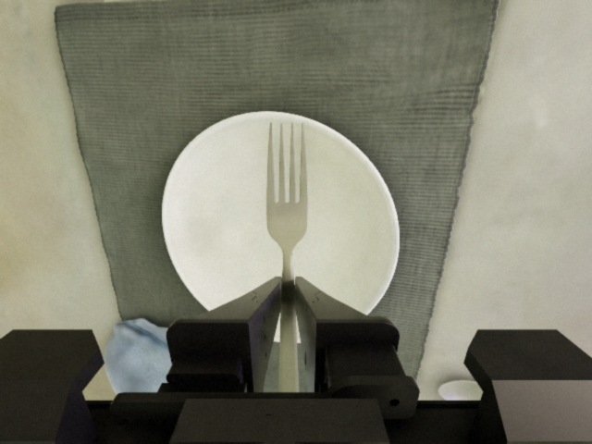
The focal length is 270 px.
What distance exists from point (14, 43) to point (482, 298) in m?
0.46

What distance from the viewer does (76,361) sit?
76mm

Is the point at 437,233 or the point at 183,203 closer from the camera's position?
the point at 437,233

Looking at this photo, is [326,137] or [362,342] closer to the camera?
[362,342]

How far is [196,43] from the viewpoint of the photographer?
0.20 metres

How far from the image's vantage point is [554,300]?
0.21 meters

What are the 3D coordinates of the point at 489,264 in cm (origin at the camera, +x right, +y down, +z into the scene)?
(15.3, 3.3, 21.5)

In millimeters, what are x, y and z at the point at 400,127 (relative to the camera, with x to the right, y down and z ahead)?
(75, -68, 195)

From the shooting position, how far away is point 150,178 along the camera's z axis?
0.825 feet

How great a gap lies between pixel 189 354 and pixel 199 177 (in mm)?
159

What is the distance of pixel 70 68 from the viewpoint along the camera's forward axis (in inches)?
9.10

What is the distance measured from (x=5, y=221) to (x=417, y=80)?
450 millimetres

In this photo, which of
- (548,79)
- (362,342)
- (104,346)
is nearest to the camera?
(362,342)

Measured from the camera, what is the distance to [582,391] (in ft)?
0.23

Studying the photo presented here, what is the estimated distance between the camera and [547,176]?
188 mm

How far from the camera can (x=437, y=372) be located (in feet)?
0.84

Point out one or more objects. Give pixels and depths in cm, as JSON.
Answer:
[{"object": "silver fork", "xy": [290, 228], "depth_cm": 16.6}]

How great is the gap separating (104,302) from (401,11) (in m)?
0.40
